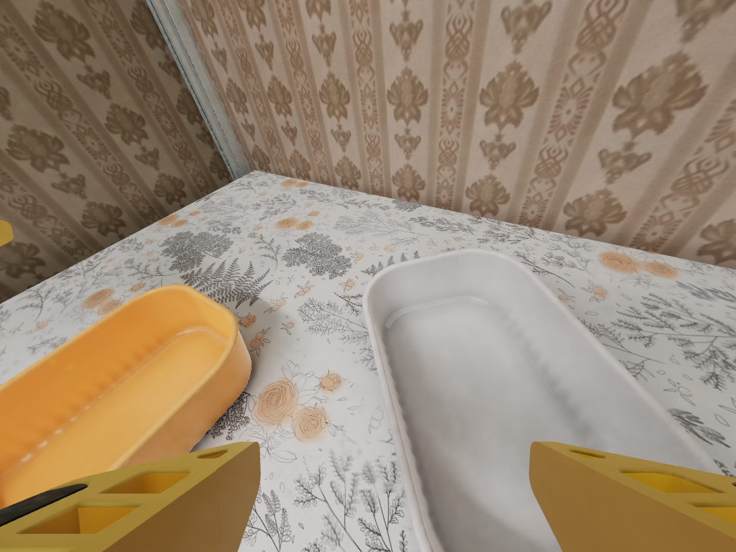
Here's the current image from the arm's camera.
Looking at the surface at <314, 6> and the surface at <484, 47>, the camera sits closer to the surface at <484, 47>.
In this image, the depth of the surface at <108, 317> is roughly 0.269m.
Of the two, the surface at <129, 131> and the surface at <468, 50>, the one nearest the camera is the surface at <468, 50>.
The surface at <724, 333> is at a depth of 0.252m.
